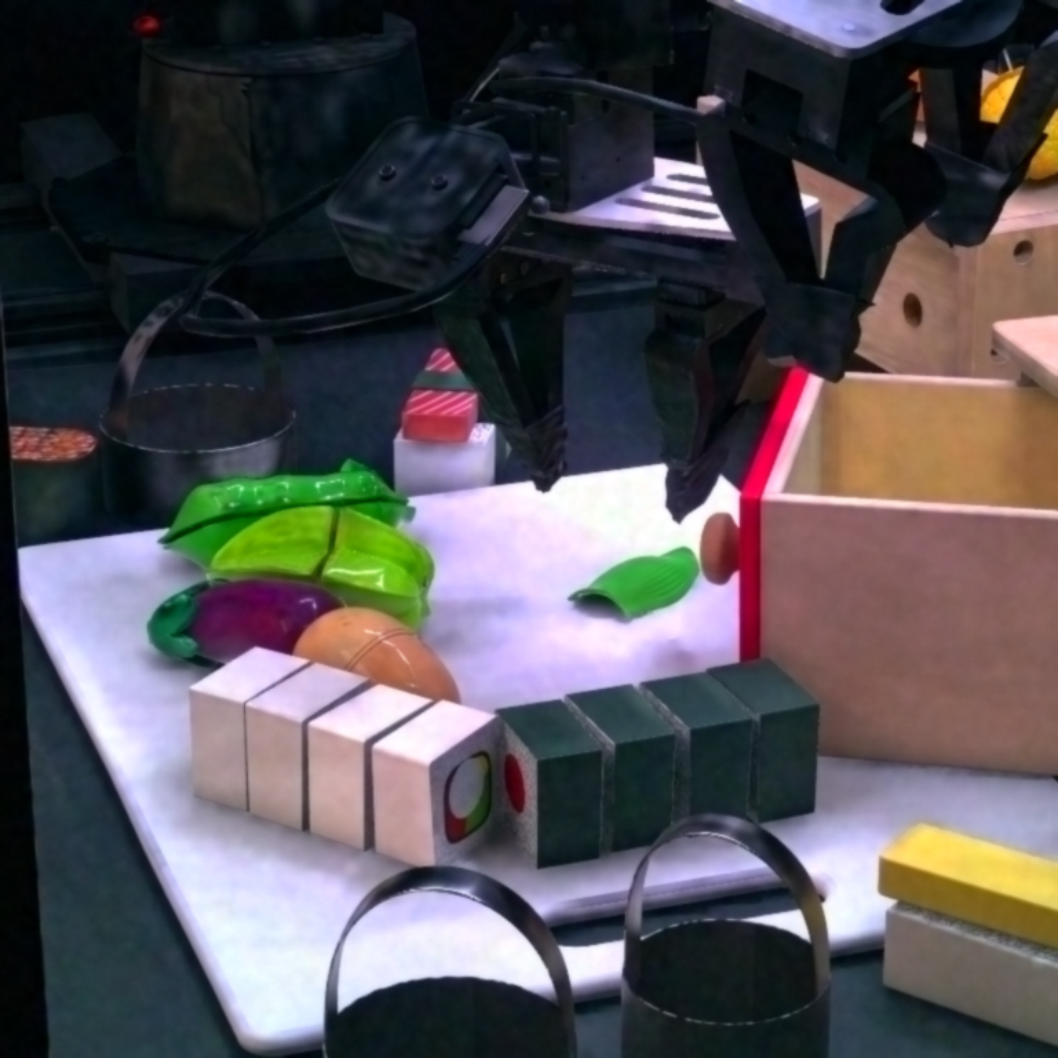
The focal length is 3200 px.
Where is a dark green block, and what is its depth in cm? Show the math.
Position in the image: (566, 801)
Opposite edges: (546, 701), (558, 864)
Span in pixels = sqrt((558 - 546)**2 + (864 - 701)**2) = 163 px
True span ~ 5.0 cm
Distance from the camera = focal length * true span / span in pixels = 3200 * 5.0 / 163 = 98.2 cm
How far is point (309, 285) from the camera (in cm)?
139.4
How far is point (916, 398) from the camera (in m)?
1.067
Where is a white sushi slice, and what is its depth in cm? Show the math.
Position in the image: (277, 750)
Opposite edges: (256, 815), (321, 664)
Span in pixels = sqrt((321 - 256)**2 + (815 - 664)**2) = 164 px
True span ~ 5.0 cm
Distance from the camera = focal length * true span / span in pixels = 3200 * 5.0 / 164 = 97.6 cm
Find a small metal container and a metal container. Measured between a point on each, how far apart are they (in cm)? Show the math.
Small metal container: at (772, 1014), depth ~ 86.7 cm
Metal container: at (451, 1025), depth ~ 83.9 cm
Difference in the image plane ~ 8.6 cm
Depth difference = 86.7 - 83.9 = 2.8 cm
Straight-line distance = sqrt(difference in the image plane**2 + depth difference**2) = sqrt(8.6**2 + 2.8**2) = 9.0 cm
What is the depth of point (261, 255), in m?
1.379
